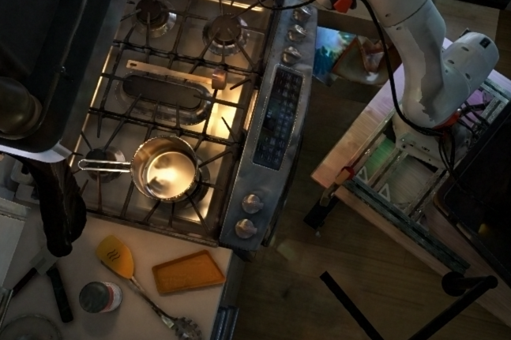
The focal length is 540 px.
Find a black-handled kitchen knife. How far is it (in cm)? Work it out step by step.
Pixel: (61, 294)
Opposite edges: (51, 266), (69, 322)
Apparent span = √((69 − 51)² + (322 − 266)²) = 59 px
True span ≈ 15.6 cm
Depth = focal length × true span ÷ apparent span = 540 × 15.6 ÷ 59 = 142.8 cm
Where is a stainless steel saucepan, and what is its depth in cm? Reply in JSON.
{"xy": [155, 162], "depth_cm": 148.1}
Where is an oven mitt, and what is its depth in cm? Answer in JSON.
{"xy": [65, 194], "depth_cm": 109.2}
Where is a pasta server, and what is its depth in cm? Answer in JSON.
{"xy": [178, 319], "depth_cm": 141.3}
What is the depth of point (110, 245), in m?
1.447
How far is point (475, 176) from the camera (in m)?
1.353
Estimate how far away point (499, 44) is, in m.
2.607
